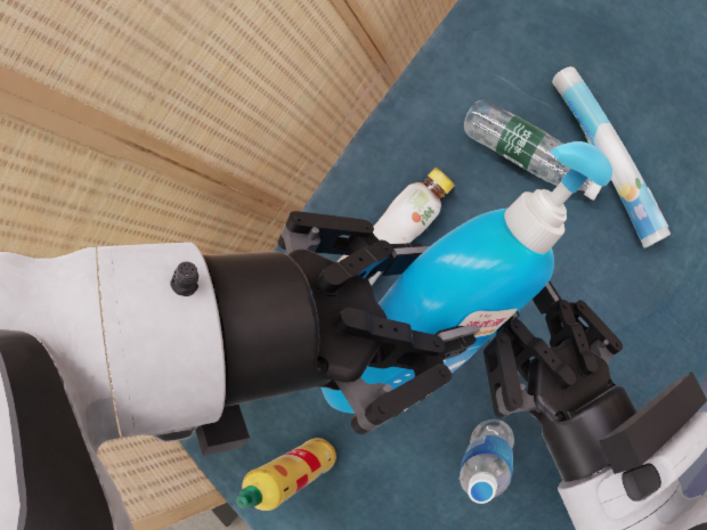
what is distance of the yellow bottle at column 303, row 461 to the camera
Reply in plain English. Along the camera's viewing axis, the yellow bottle at column 303, row 461 is 58.9 centimeters out.
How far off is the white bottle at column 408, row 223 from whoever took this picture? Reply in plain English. Looking through the camera, the white bottle at column 408, row 223 is about 61.4 centimeters away.
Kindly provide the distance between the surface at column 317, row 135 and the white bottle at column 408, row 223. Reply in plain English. The vector from the surface at column 317, row 135 to the white bottle at column 408, row 223 has a length of 55.2 centimeters.
